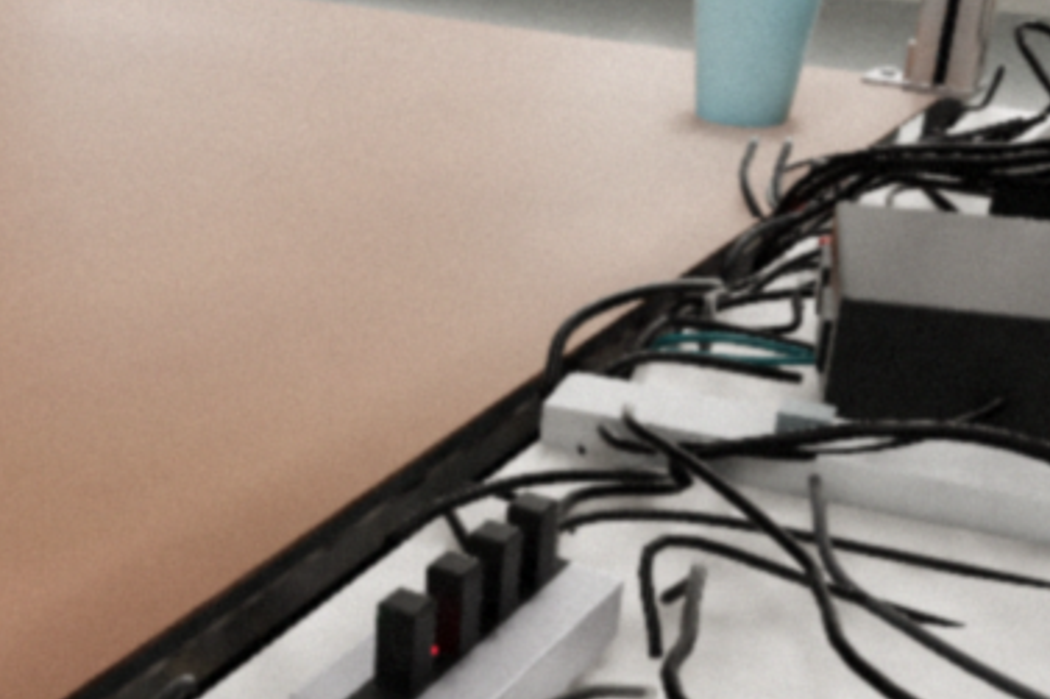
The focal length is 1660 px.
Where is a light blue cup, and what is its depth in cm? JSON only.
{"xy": [764, 59], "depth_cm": 95.1}
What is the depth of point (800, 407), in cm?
54.2
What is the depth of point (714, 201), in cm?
82.8
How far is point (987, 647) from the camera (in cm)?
45.6
